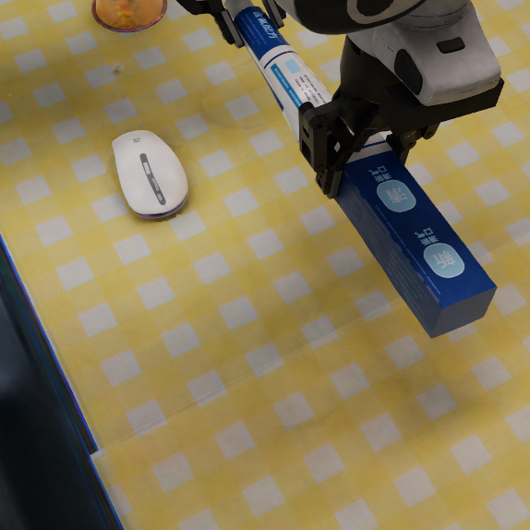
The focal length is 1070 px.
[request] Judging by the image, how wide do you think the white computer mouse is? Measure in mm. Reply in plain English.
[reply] About 59 mm across.
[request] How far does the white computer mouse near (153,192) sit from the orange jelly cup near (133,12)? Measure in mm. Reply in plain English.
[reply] The distance is about 249 mm.
